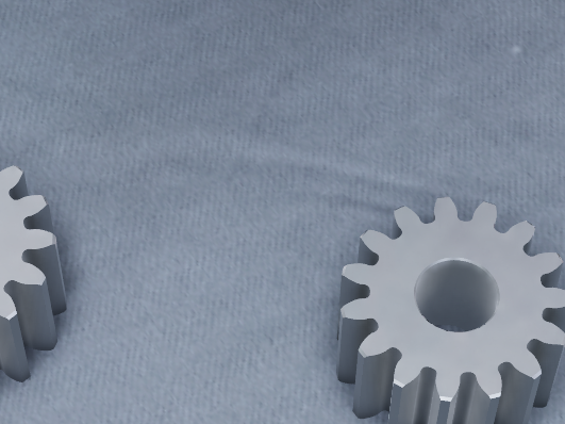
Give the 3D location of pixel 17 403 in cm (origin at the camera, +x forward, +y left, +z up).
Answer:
(36.4, 5.0, -3.6)

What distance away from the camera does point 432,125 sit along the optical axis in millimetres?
399

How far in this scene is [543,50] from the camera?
1.343 feet

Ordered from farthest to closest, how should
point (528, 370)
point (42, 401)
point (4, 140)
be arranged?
point (4, 140), point (42, 401), point (528, 370)

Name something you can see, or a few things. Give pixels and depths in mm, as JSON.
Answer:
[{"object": "gear", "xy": [427, 360], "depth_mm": 341}]

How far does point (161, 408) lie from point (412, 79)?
9.2 centimetres

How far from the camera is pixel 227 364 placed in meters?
0.369

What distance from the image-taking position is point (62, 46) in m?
0.408

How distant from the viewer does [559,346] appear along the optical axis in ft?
1.128

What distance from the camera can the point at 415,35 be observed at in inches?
16.18

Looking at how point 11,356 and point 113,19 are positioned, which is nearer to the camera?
point 11,356

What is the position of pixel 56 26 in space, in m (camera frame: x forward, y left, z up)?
(0.411, 0.048, 0.040)

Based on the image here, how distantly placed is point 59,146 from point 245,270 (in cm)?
4.8

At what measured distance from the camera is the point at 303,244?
1.258 feet

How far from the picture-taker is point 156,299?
37.6 cm

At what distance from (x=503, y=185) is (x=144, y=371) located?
0.083 meters

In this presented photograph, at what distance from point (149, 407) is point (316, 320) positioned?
37 millimetres

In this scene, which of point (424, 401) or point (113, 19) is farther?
point (113, 19)
